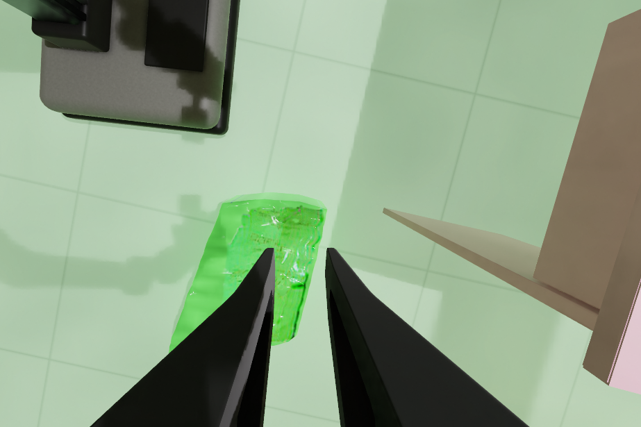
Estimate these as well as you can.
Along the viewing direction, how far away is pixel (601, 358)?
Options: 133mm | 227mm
227mm
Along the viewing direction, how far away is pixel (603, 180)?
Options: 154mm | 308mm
308mm
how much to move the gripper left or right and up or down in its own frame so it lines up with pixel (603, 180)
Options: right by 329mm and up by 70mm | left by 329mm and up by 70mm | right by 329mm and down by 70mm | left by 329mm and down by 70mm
right by 329mm and down by 70mm
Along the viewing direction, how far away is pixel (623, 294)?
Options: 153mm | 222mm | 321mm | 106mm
222mm
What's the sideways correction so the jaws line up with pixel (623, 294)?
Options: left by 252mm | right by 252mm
right by 252mm
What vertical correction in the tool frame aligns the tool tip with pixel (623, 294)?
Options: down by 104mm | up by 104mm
down by 104mm
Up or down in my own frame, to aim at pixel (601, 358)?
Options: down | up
down
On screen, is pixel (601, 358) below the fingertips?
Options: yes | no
yes
